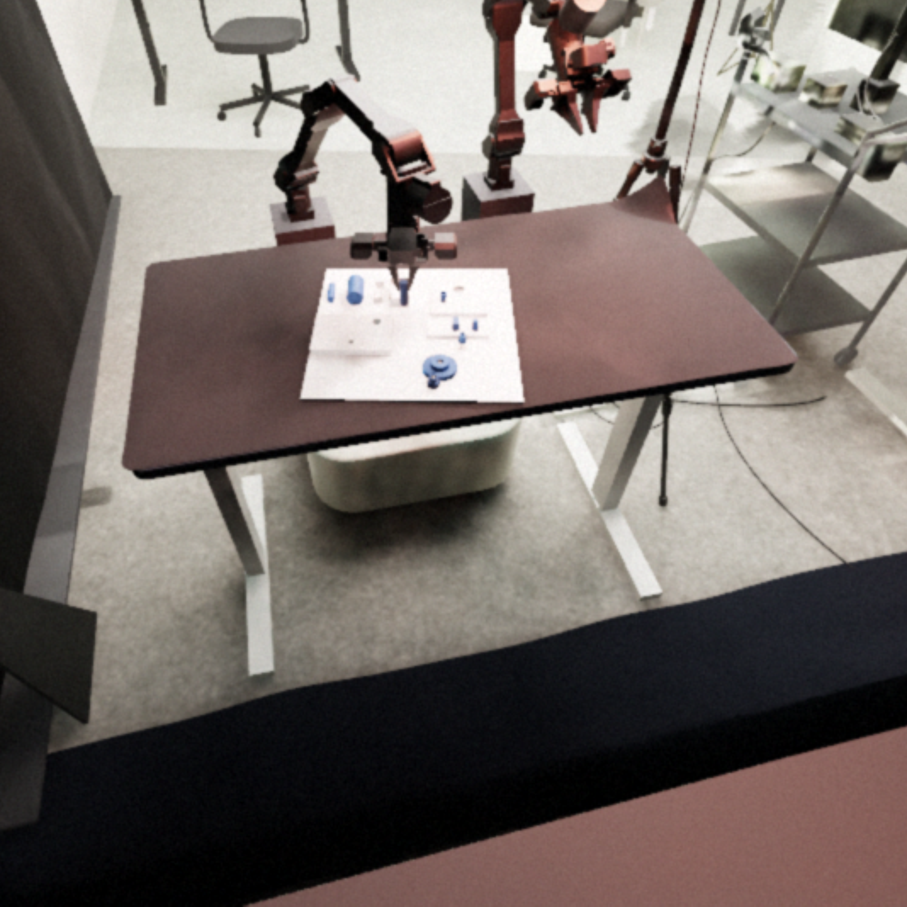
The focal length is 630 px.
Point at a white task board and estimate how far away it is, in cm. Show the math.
Location: (355, 345)
Edges: (312, 337), (515, 337)
Size in pixels = 515 - 312 = 203 px
True size ≈ 38.1 cm
Depth = focal length × true size / size in pixels = 630 × 38.1 / 203 = 118.2 cm
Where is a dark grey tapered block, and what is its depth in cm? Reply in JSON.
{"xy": [33, 637], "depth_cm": 150.9}
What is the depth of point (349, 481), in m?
1.79
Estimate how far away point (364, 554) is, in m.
1.86
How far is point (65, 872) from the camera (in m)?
1.36
